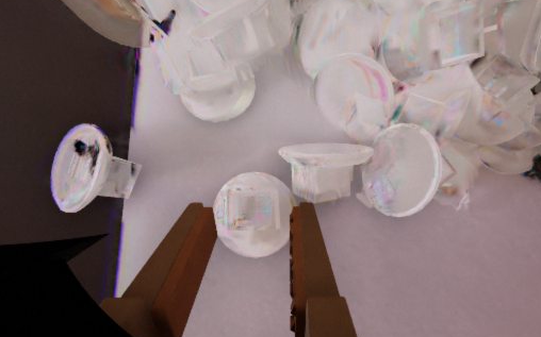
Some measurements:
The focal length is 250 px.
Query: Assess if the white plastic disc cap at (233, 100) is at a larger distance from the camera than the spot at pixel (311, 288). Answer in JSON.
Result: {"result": true}
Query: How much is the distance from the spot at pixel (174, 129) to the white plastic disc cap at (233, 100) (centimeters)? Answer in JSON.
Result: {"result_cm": 3.0}
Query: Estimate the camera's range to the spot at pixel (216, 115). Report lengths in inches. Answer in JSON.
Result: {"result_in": 4.3}
